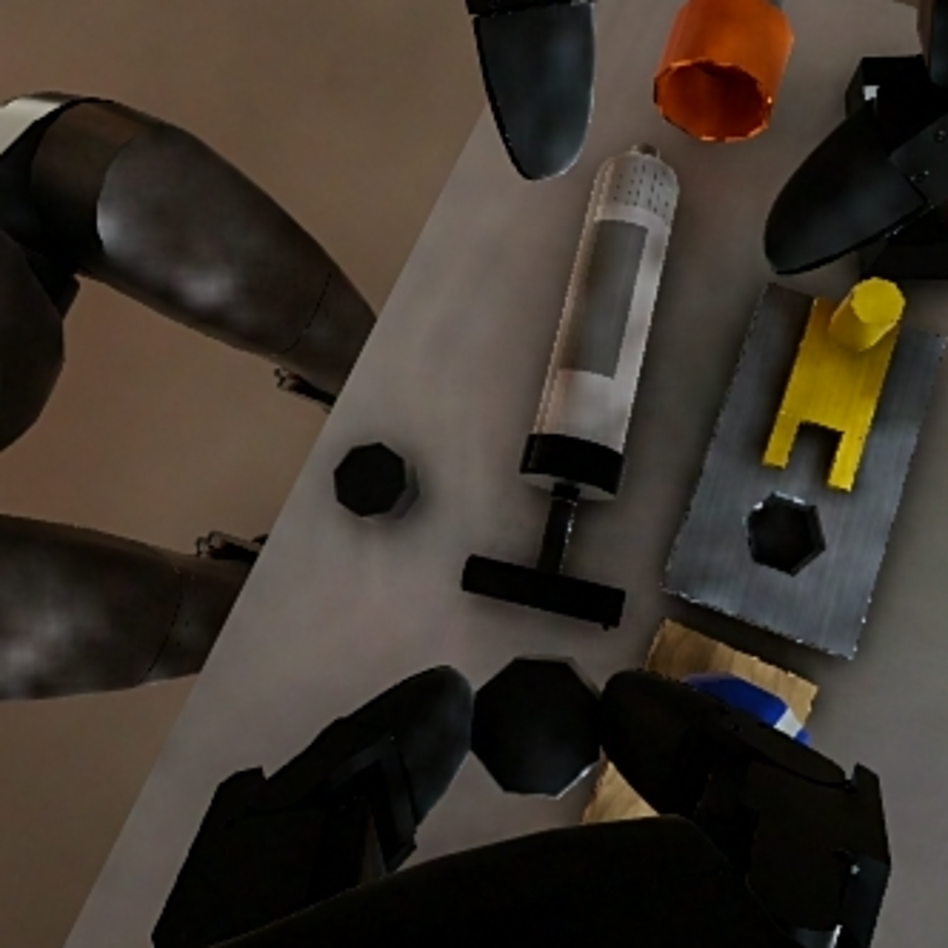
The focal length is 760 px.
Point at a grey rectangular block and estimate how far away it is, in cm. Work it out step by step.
Position in the image: (783, 452)
Opposite edges: (755, 624), (871, 277)
Apparent size = sqrt((871 - 755)^2 + (624 - 277)^2) = 366 px
Physical size ≈ 12.8 cm
Distance = focal length * physical size / apparent size = 760 * 12.8 / 366 = 26.6 cm
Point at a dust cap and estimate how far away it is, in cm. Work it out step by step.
Position in the image: (541, 712)
Opposite edges: (536, 654), (536, 796)
Apparent size = 796 - 654 = 142 px
Physical size ≈ 2.9 cm
Distance = focal length * physical size / apparent size = 760 * 2.9 / 142 = 15.5 cm
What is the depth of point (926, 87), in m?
0.14
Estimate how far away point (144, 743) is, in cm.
101.6
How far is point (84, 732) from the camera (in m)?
1.02
